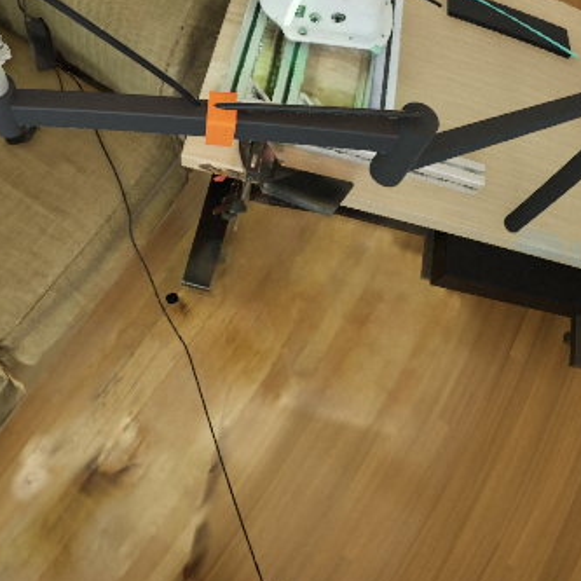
i need the depth for the surface at (68, 445)
=> 1.30 m
how far the surface at (86, 386) from the surface at (475, 412)
=> 1.01 m
Which object lies further away from the lens, the surface at (211, 328) or the surface at (330, 53)?
=> the surface at (211, 328)
Is the separation between the surface at (56, 485) and the camera under 0.6 m? Write 1 for yes and 0 for no.
=> 0
Give the depth of the surface at (435, 499) relative to the camera.
=> 1.42 m
